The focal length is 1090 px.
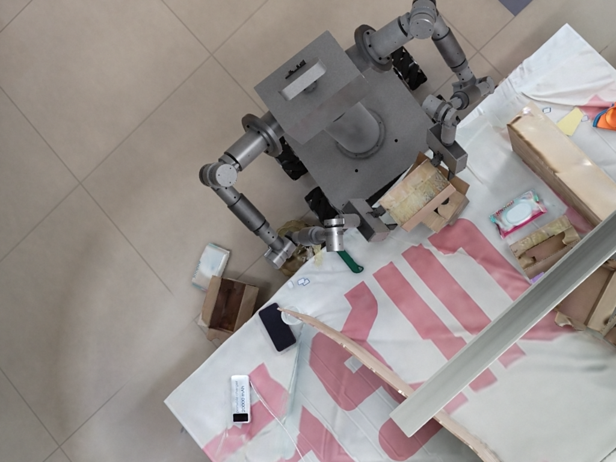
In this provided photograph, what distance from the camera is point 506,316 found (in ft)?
5.343

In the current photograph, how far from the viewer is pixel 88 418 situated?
461.0 centimetres

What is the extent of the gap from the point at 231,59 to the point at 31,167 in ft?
3.329

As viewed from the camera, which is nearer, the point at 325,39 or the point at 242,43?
the point at 325,39

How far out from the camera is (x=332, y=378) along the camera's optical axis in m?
3.868

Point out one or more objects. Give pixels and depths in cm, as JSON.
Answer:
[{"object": "white pack", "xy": [216, 263], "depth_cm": 447.4}, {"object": "brown cardboard sheet", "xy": [394, 378], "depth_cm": 361.6}, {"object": "open brown carton", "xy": [227, 301], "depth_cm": 450.9}, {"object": "wet wipes pack", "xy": [515, 210], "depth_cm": 369.2}, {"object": "phone", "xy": [281, 343], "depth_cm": 391.8}, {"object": "white power bank", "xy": [240, 385], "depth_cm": 392.1}]

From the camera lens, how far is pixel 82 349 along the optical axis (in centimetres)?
465.2

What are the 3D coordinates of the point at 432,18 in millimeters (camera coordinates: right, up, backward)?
(372, 636, -3261)

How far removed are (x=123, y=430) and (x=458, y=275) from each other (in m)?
1.652

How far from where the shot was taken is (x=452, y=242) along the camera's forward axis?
381.7 centimetres

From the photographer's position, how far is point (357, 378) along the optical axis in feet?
12.620

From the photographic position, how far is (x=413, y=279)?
12.585ft

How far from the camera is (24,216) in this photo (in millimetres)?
4790

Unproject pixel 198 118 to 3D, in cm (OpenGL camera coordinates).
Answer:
(-46.5, 48.0, -463.8)

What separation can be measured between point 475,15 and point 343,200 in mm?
962

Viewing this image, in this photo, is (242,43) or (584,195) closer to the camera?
(584,195)

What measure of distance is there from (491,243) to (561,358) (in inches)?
17.92

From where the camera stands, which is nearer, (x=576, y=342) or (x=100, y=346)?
(x=576, y=342)
